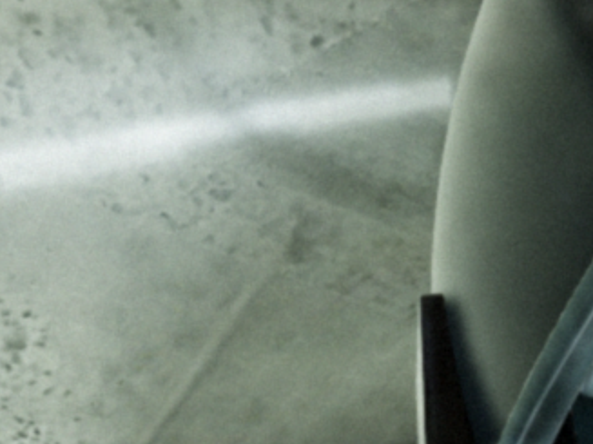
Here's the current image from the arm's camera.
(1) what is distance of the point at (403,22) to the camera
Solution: 20.4 cm
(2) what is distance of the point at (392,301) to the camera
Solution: 27.3 cm
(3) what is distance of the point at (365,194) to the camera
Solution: 24.0 cm
